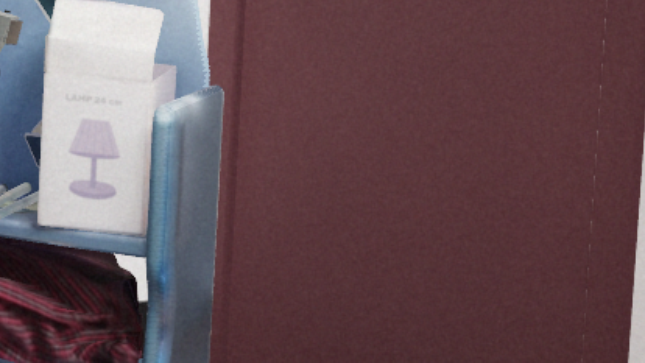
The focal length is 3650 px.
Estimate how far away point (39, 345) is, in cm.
343.5
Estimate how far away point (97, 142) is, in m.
3.369
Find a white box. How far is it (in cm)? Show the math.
Location: (88, 122)
Edges: (92, 230), (117, 3)
Span in the image = √((117 - 92)² + (230 - 3)²) = 228 px
Actual span ≈ 21.1 cm
Depth = focal length · actual span / span in the image = 3650 · 21.1 / 228 = 337.8 cm
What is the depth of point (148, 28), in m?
3.365
